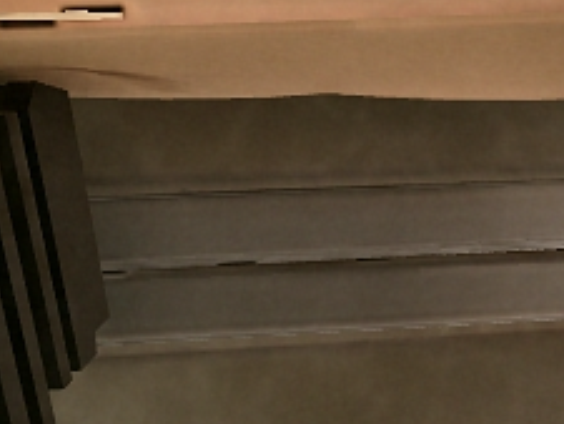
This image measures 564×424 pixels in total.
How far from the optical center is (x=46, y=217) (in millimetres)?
76

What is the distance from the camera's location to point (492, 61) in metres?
0.070

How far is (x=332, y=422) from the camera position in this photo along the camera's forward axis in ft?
0.465

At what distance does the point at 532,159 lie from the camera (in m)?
0.141
